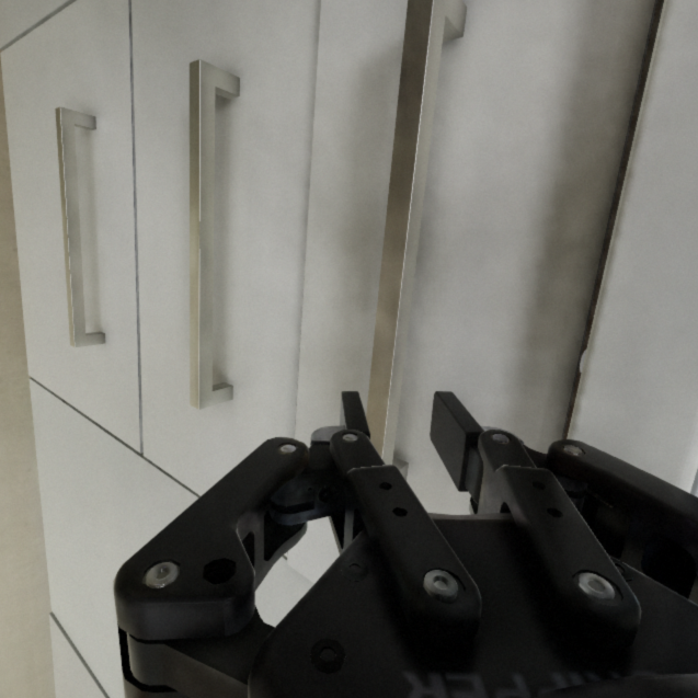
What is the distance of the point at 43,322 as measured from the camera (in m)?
0.553

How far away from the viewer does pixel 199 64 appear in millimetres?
247

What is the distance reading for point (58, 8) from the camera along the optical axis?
1.321ft

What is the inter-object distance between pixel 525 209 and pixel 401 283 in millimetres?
62

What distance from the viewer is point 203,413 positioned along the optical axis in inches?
14.03

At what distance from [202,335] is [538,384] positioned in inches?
8.63

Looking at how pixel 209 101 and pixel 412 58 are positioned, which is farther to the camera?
pixel 209 101

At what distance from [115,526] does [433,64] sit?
58.1 cm

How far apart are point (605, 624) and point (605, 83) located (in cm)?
18.0

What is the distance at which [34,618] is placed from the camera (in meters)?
0.801

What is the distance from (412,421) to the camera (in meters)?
0.229

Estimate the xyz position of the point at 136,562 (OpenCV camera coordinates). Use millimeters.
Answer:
(-38, 38, 72)

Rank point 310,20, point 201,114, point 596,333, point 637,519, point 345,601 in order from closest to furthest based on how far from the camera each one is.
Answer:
1. point 345,601
2. point 637,519
3. point 596,333
4. point 310,20
5. point 201,114

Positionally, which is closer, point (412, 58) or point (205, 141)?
point (412, 58)

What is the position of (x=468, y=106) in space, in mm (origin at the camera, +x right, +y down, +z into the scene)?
(54, -111, 186)

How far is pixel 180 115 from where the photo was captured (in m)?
0.315

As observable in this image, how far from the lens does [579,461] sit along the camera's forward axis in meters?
0.115

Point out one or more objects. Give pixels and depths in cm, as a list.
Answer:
- white drawer (54, 202): 47.7 cm
